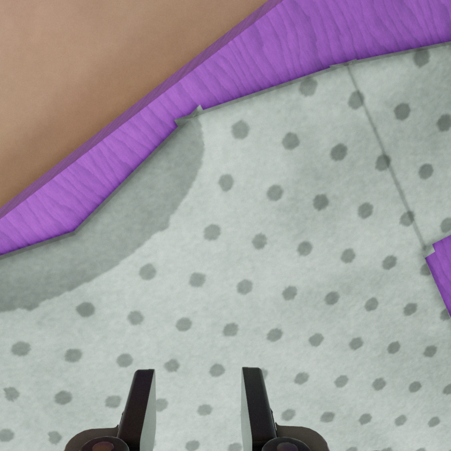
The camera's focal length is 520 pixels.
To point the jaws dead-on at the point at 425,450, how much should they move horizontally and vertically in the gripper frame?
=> Right: 5.7 inches, then down: 5.0 inches.
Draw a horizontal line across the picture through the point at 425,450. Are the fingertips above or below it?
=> Above.
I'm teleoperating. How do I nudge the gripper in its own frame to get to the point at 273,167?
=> Right: 1.3 inches, then up: 2.5 inches, then forward: 3.6 inches.
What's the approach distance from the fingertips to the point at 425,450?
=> 6.0 inches.
